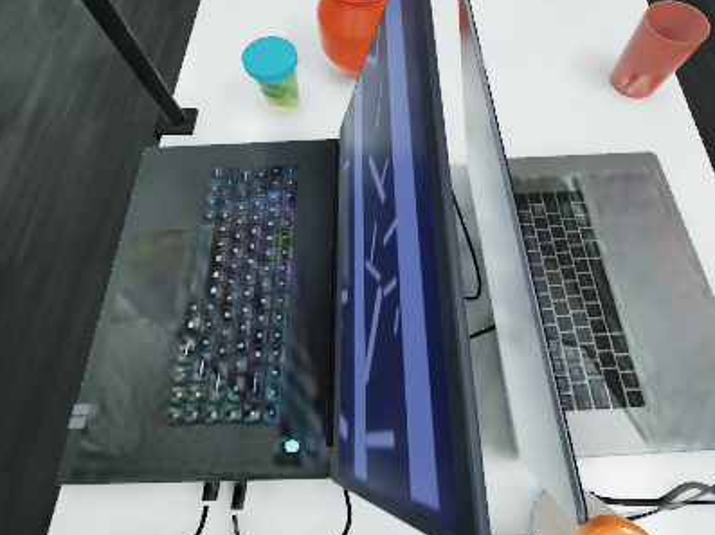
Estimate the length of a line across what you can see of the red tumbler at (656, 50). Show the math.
Actual size ~ 7.7 cm
Edge pixels: (634, 29), (676, 68)
Size in pixels = sqrt((676 - 634)**2 + (68 - 29)**2) = 57 px
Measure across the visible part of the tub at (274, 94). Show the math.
Actual size ~ 5.3 cm
Edge pixels: (261, 97), (298, 87)
Size in pixels = sqrt((298 - 261)**2 + (97 - 87)**2) = 38 px
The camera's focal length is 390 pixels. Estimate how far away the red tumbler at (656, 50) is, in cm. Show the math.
Depth = focal length * actual size / size in pixels = 390 * 7.7 / 57 = 52.7 cm
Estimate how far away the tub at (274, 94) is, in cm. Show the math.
Depth = focal length * actual size / size in pixels = 390 * 5.3 / 38 = 54.4 cm
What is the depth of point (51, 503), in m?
1.02
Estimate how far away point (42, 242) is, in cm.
131.8
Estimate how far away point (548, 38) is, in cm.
62.3
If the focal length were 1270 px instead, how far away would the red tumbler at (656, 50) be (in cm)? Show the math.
Depth = focal length * actual size / size in pixels = 1270 * 7.7 / 57 = 171.6 cm
